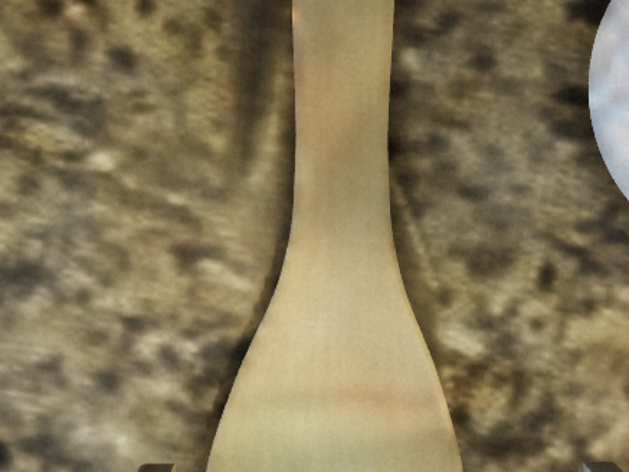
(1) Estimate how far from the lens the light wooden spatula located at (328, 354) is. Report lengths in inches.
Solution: roughly 9.1 inches
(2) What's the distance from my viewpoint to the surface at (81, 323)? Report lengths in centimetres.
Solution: roughly 23.8 centimetres
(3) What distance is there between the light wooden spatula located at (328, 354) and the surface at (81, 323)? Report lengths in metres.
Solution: roughly 0.059 metres
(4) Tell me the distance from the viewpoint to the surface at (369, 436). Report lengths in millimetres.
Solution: roughly 233 millimetres
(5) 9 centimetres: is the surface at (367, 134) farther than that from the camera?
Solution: yep
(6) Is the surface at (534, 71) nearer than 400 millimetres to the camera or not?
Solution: yep
